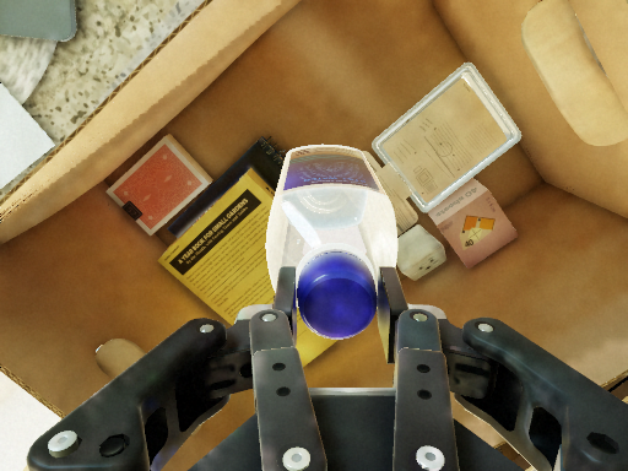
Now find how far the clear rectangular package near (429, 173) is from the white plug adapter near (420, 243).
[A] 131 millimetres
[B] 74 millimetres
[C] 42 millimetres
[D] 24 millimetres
B
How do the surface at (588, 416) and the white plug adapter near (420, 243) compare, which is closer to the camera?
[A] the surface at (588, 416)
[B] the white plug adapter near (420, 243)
A
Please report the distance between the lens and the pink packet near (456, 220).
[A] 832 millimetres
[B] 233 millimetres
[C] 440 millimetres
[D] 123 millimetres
C
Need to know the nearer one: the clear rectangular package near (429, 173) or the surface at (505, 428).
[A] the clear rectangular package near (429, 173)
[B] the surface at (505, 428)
B
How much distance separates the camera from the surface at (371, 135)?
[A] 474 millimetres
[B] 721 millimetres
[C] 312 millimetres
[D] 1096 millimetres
A
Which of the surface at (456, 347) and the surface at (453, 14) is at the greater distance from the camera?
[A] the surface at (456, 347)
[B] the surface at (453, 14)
B
